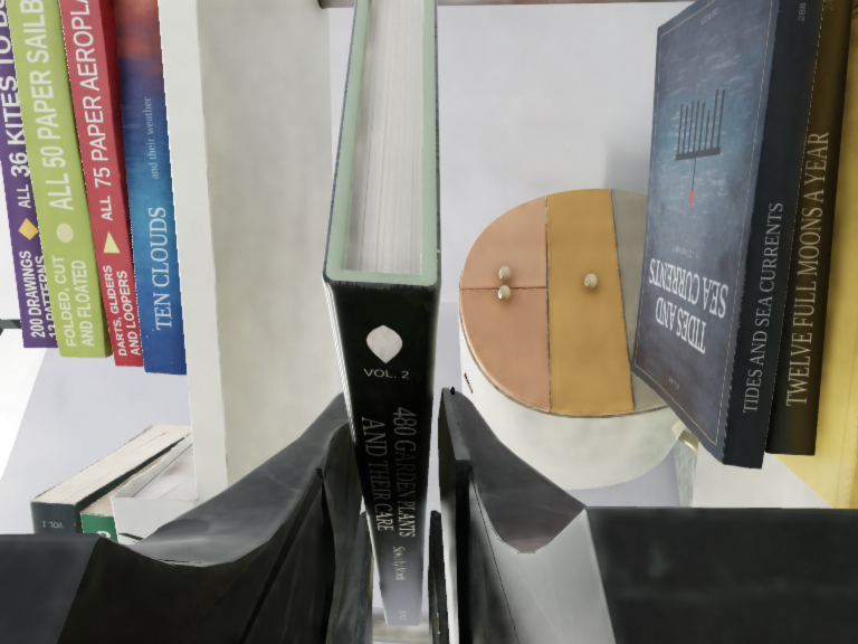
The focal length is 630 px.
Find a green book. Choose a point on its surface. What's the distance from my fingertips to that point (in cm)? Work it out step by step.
Where the fingertips would meet: pixel (400, 387), depth ≈ 14.4 cm
Green book: pixel (60, 268), depth ≈ 27.9 cm
Forward = object depth - fingertip depth = 27.9 - 14.4 = 13.5 cm
Right of the fingertips ≈ -15.5 cm
Down from the fingertips ≈ -3.8 cm
Total distance = sqrt(forward^2 + right^2 + down^2) = sqrt(13.5^2 + (-15.5)^2 + (-3.8)^2) = 20.9 cm
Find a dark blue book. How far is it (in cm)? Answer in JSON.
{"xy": [699, 293], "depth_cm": 30.6}
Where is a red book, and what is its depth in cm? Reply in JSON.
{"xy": [89, 92], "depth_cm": 25.7}
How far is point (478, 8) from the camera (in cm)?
51.1
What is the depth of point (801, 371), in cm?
26.8
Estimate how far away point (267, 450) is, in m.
0.34
